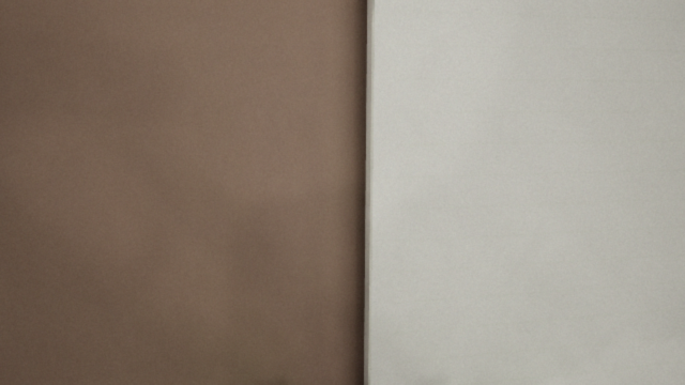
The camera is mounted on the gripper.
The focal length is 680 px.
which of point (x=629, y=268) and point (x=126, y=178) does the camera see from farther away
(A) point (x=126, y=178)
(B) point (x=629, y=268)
B
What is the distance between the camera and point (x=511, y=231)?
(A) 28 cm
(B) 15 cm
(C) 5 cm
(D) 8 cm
B
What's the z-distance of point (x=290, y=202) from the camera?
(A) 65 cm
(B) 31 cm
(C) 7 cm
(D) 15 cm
D
